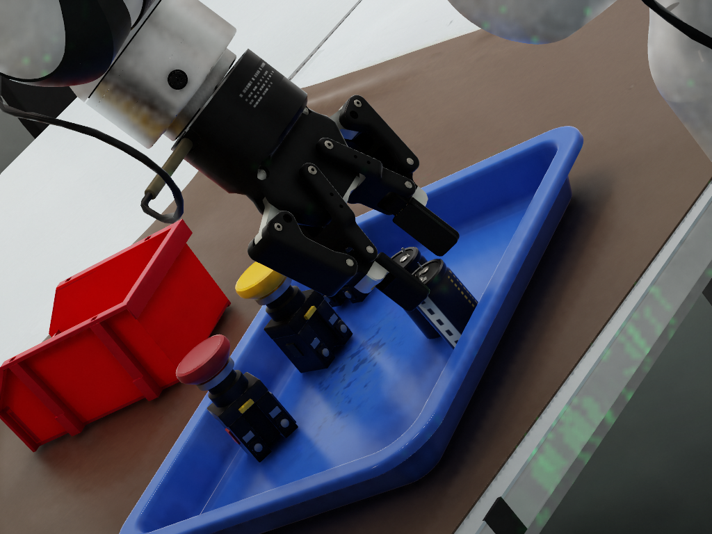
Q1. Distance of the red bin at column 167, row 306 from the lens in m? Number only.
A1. 1.61

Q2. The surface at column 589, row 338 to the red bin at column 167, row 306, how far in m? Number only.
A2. 0.47

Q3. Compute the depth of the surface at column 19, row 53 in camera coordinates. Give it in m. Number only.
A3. 1.12

